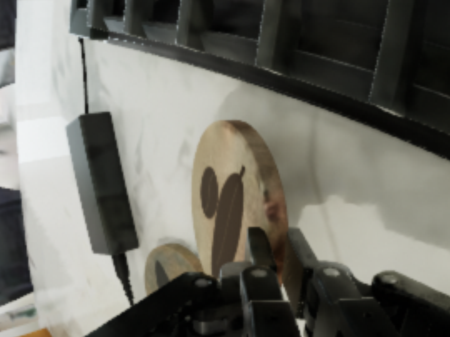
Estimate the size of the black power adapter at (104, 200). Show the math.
Actual size ≈ 12.5 cm
Opposite edges: (86, 113), (116, 254)
Apparent size = √((116 − 86)² + (254 − 113)²) = 144 px
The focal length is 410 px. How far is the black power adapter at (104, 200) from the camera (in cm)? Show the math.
Depth = focal length × actual size / apparent size = 410 × 12.5 / 144 = 35.6 cm
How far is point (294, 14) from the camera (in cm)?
15.8
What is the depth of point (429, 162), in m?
0.15
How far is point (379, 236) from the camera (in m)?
0.17
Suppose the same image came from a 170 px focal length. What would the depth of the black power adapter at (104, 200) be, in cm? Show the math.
Depth = focal length × actual size / apparent size = 170 × 12.5 / 144 = 14.8 cm
